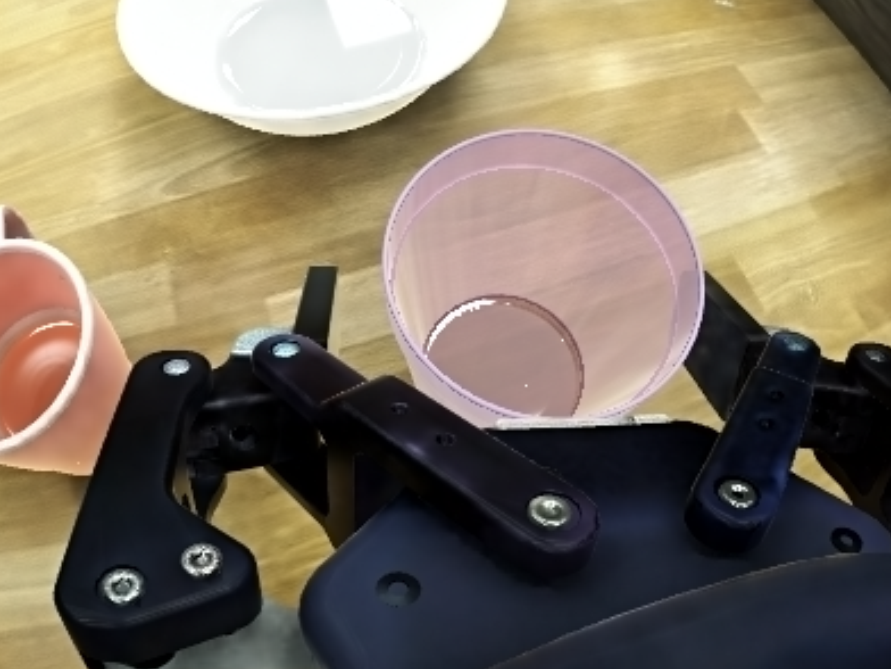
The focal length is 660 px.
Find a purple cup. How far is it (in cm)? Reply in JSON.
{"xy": [505, 283], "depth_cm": 21.6}
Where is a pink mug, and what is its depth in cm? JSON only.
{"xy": [39, 337], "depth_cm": 19.6}
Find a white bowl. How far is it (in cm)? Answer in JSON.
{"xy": [414, 7], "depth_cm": 29.0}
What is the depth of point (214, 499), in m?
0.110
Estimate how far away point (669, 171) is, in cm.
25.4
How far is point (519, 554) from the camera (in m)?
0.068
